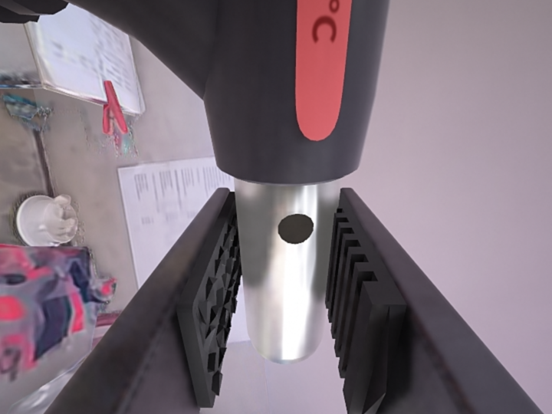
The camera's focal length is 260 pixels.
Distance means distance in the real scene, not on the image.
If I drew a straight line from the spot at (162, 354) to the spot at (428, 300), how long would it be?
Looks like 31 mm.
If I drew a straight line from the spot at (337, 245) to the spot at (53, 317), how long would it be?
Looks like 401 mm.
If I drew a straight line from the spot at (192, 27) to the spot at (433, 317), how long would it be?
Looks like 46 mm.
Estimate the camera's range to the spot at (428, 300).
The spot at (428, 300) sits about 31 mm away.
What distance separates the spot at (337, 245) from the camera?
It's about 49 mm away.
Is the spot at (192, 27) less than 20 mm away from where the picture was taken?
nope
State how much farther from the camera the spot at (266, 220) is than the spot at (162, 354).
21 mm.
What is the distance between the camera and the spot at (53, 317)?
309 mm, roughly.
